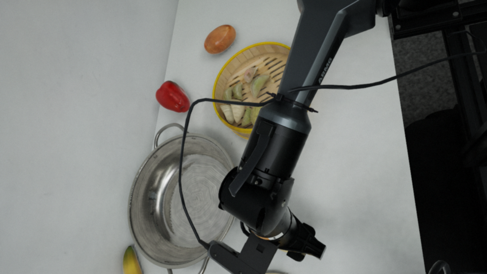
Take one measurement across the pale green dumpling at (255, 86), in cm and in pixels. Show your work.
Real size ≈ 4.7 cm
Opposite edges: (251, 93), (263, 75)
Apparent size = √((263 - 251)² + (93 - 75)²) = 22 px
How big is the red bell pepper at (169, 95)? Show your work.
Real size ≈ 9.2 cm
Opposite edges: (160, 86), (187, 111)
Apparent size = √((187 - 160)² + (111 - 86)²) = 37 px
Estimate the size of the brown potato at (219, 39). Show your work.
Real size ≈ 9.4 cm
Opposite edges: (207, 52), (232, 26)
Apparent size = √((232 - 207)² + (52 - 26)²) = 36 px
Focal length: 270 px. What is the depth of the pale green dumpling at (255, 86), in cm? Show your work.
Distance from the camera = focal length · real size / apparent size = 270 · 4.7 / 22 = 57.7 cm
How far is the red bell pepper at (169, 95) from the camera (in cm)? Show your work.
Distance from the camera = focal length · real size / apparent size = 270 · 9.2 / 37 = 67.1 cm
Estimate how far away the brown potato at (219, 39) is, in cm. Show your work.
Distance from the camera = focal length · real size / apparent size = 270 · 9.4 / 36 = 70.5 cm
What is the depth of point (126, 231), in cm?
65.5
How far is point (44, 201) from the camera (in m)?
0.50
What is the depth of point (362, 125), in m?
0.53
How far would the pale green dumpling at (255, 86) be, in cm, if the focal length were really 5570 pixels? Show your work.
Distance from the camera = focal length · real size / apparent size = 5570 · 4.7 / 22 = 1190.0 cm
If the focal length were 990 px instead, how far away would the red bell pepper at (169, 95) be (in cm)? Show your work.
Distance from the camera = focal length · real size / apparent size = 990 · 9.2 / 37 = 246.2 cm
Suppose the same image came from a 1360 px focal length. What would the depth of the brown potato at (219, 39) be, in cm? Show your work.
Distance from the camera = focal length · real size / apparent size = 1360 · 9.4 / 36 = 355.1 cm
